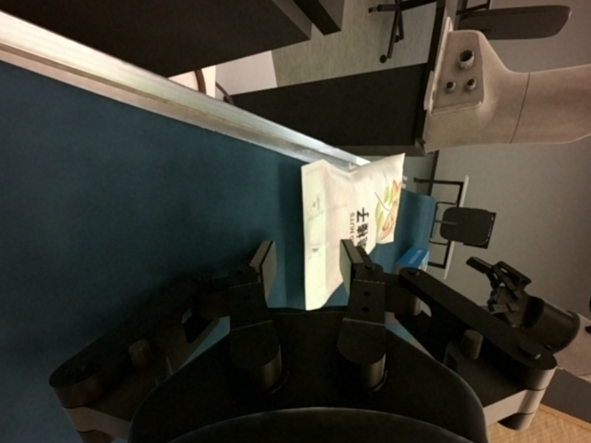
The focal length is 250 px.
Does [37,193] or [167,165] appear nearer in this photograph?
[37,193]

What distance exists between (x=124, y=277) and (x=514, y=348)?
5.27 inches

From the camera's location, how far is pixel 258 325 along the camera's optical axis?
0.068 m

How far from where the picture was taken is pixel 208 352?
0.231 feet

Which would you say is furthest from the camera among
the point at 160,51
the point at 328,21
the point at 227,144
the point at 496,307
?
the point at 496,307

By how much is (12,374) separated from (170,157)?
86 millimetres

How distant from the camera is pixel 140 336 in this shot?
0.077m

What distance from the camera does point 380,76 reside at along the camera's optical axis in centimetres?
49.4

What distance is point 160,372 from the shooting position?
74 millimetres

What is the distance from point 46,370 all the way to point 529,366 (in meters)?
0.146

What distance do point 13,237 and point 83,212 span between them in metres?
0.017

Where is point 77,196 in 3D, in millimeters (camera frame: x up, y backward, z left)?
(7, -86, 70)

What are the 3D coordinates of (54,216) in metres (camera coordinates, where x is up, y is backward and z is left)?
(0.001, -0.082, 0.074)

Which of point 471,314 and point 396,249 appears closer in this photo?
point 471,314

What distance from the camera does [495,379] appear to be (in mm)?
61

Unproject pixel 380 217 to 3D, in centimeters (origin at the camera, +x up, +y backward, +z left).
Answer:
(0.2, -22.8, -8.2)

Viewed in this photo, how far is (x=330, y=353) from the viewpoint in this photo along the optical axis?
67mm

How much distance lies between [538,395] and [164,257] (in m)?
0.136

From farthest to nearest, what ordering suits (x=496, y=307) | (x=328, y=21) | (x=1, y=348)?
(x=496, y=307) > (x=328, y=21) > (x=1, y=348)

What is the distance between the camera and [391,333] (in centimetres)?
7.2

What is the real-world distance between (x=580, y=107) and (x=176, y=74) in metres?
0.534

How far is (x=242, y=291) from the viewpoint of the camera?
89mm

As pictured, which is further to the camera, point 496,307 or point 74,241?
point 496,307
